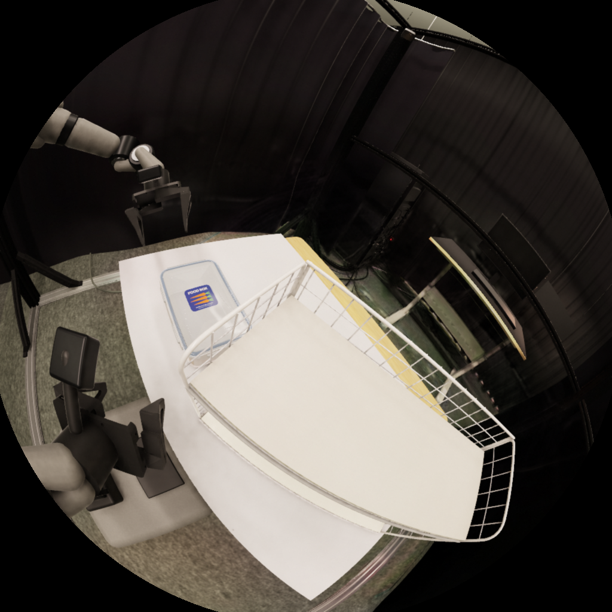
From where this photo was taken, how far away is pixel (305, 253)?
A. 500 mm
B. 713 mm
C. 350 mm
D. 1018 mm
B. 713 mm
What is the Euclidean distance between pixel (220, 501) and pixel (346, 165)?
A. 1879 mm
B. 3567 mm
A. 1879 mm
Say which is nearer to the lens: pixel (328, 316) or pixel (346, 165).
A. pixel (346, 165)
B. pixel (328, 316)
B. pixel (328, 316)
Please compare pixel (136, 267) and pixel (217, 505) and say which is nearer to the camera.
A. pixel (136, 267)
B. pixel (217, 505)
B. pixel (217, 505)
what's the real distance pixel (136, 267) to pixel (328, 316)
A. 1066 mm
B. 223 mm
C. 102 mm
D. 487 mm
D. 487 mm
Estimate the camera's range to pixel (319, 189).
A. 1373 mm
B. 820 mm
A. 1373 mm
